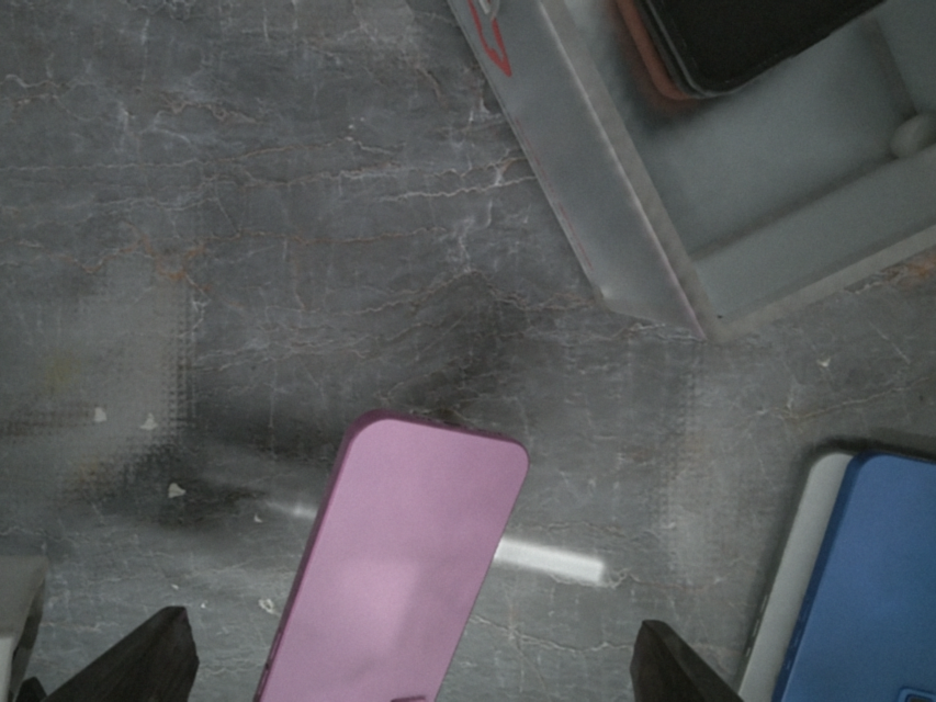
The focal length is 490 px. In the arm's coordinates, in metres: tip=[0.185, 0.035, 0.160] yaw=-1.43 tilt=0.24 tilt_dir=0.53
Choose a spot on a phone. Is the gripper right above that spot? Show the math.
Phone: pixel (413, 490)
Where the gripper would land: (438, 483)
Gap right in the picture ≈ -0.008 m
Gap up in the picture ≈ -0.002 m
Picture right, in the arm's axes = (cos(yaw), sin(yaw)) = (cos(-1.43), sin(-1.43)) = (0.140, -0.990)
Picture up, in the arm's axes = (-sin(yaw), cos(yaw)) = (0.990, 0.140)
Move = gap right × picture right + gap up × picture up = -0.008 × (0.140, -0.990) + (-0.002) × (0.990, 0.140) = (-0.003, 0.008) m
Target = tip + move = (0.185, 0.035) + (-0.003, 0.008) = (0.182, 0.043) m
Length of the move = √((-0.003)² + 0.008²) = 0.009 m
Lined up (within 0.02 m)? 0.009 < 0.02, so yes
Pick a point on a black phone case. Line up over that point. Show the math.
Black phone case: pixel (650, 21)
Where the gripper would land: (438, 483)
Gap right in the picture ≈ 0.073 m
Gap up in the picture ≈ 0.175 m
Picture right, in the arm's axes = (cos(yaw), sin(yaw)) = (cos(-1.43), sin(-1.43)) = (0.140, -0.990)
Picture up, in the arm's axes = (-sin(yaw), cos(yaw)) = (0.990, 0.140)
Move = gap right × picture right + gap up × picture up = 0.073 × (0.140, -0.990) + 0.175 × (0.990, 0.140) = (0.183, -0.048) m
Target = tip + move = (0.185, 0.035) + (0.183, -0.048) = (0.368, -0.013) m
Length of the move = √(0.183² + (-0.048)²) = 0.189 m
Lined up before the move (within 0.02 m)? 0.189 ≥ 0.02, so no
